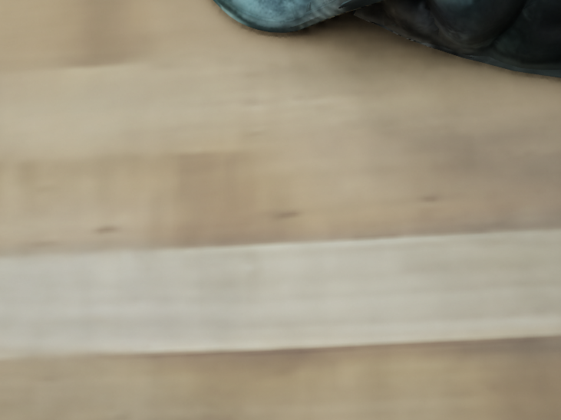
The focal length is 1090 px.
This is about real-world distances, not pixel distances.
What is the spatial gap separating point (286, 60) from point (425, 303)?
0.245ft

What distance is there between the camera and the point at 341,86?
0.292m

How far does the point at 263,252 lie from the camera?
284mm

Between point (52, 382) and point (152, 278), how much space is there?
3.7 cm

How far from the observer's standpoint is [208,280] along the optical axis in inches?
11.15

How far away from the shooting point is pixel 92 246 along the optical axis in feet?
0.944

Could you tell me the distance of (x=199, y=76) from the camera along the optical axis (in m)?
0.296

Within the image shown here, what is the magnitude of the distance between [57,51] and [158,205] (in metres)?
0.054

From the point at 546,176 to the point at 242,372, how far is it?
0.092 meters

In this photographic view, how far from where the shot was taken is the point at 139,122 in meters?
0.294

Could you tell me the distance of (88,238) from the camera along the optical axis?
0.946ft

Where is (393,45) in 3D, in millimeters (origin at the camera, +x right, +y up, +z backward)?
(30, 44, -293)

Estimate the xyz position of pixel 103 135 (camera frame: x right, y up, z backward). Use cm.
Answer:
(-4.8, 2.0, -29.4)

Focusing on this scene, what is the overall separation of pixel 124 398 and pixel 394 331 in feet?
0.230

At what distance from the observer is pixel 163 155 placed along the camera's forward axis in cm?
29.2

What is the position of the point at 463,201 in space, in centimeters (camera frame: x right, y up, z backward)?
(4.7, 0.2, -28.2)

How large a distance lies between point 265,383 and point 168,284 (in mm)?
36

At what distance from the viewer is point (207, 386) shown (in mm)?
277
